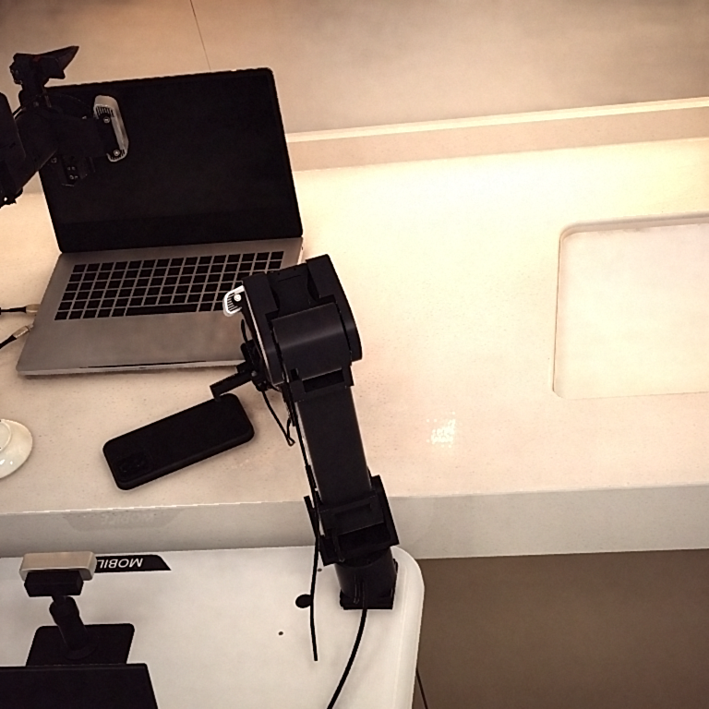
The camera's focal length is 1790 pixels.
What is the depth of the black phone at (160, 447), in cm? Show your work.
True size ≈ 16.3 cm
Endpoints: (109, 468), (246, 413)
Size in pixels = √((246 − 109)² + (468 − 413)²) = 148 px
Depth = focal length × true size / size in pixels = 1790 × 16.3 / 148 = 197.1 cm
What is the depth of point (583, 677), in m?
2.17
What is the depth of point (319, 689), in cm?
178.5
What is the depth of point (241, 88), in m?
2.14
